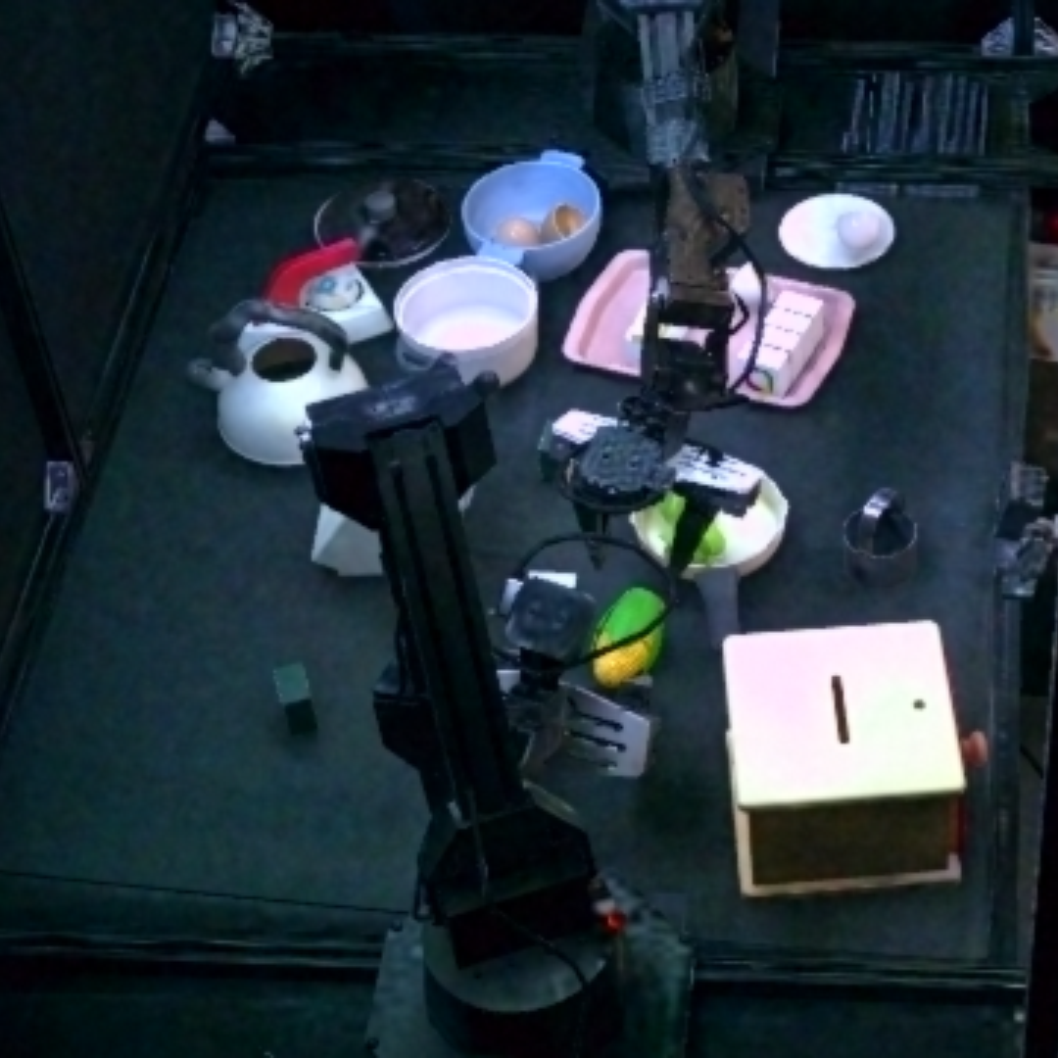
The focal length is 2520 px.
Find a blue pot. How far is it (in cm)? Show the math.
Location: (501, 195)
Opposite edges: (470, 246), (599, 195)
Size in pixels = √((599 - 470)² + (246 - 195)²) = 139 px
Actual size ≈ 12.3 cm
Depth = focal length × actual size / size in pixels = 2520 × 12.3 / 139 = 223.0 cm
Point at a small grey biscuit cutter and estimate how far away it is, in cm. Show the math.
Location: (877, 568)
Opposite edges: (844, 537), (916, 537)
Size in pixels = 916 - 844 = 72 px
Actual size ≈ 5.5 cm
Depth = focal length × actual size / size in pixels = 2520 × 5.5 / 72 = 192.5 cm
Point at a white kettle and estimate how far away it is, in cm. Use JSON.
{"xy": [263, 412], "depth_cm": 199.0}
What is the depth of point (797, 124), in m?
2.317
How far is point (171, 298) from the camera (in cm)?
217.4
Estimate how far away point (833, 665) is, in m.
1.712
